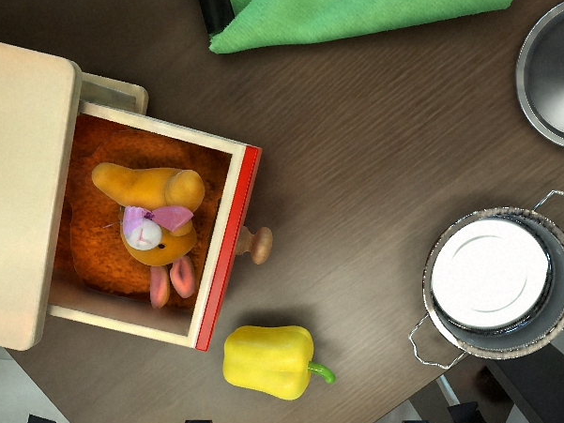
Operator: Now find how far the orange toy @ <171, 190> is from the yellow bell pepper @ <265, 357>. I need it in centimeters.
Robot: Looks like 13.0 cm.
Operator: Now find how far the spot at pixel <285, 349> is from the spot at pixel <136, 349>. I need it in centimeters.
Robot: Looks like 12.1 cm.
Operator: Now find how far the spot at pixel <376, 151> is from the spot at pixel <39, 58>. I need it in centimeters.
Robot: Looks like 20.7 cm.
